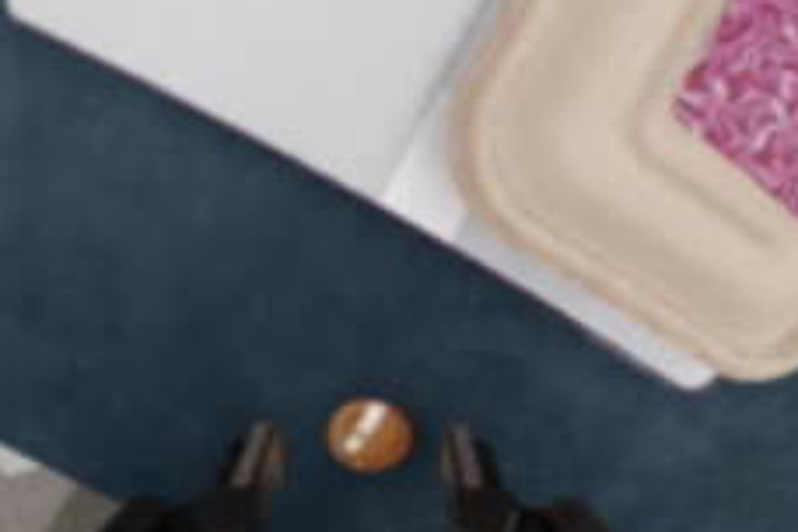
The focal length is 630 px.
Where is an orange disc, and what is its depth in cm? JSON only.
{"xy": [376, 442], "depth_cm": 21.9}
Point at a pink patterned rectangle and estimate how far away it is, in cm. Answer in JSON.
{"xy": [757, 82], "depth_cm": 13.5}
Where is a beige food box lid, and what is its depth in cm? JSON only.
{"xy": [586, 127], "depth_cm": 14.2}
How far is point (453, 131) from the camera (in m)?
0.147
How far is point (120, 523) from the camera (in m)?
0.136
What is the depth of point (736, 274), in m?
0.154
